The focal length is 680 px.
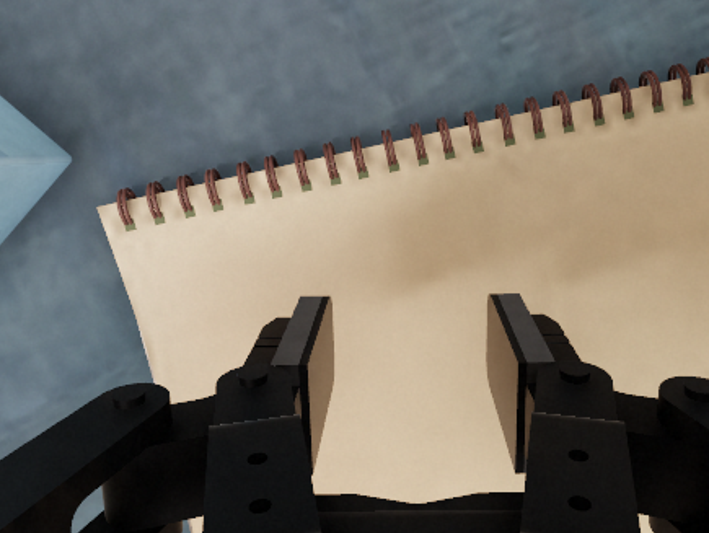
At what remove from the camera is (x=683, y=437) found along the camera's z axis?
10.2cm

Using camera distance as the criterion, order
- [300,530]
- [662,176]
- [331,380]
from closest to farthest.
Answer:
[300,530] → [331,380] → [662,176]

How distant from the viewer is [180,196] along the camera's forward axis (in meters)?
0.19

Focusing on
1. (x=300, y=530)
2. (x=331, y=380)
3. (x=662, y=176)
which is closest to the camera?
(x=300, y=530)

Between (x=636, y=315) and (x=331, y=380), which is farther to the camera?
(x=636, y=315)

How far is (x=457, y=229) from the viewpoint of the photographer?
19.3 centimetres

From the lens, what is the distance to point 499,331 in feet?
0.46

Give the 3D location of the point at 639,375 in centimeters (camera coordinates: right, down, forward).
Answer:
(8.3, 3.1, 19.7)

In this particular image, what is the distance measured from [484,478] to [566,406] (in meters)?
0.11

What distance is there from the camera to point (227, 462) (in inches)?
3.41

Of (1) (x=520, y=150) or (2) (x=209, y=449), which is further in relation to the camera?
(1) (x=520, y=150)

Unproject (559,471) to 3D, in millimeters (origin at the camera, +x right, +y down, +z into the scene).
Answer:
(24, 24, 81)

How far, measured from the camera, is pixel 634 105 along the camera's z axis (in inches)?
7.25

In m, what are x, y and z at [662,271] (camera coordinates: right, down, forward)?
(0.088, 0.001, 0.192)

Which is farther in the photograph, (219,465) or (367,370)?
(367,370)

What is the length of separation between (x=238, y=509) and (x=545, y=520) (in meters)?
0.03

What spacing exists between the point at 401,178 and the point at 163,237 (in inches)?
2.72

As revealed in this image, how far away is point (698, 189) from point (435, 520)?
0.476ft

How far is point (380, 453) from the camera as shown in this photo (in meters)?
0.20

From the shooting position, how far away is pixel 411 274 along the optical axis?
0.641 feet

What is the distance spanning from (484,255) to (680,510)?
0.10 metres

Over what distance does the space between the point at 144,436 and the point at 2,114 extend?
0.12 m

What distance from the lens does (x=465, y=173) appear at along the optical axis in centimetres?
19.0
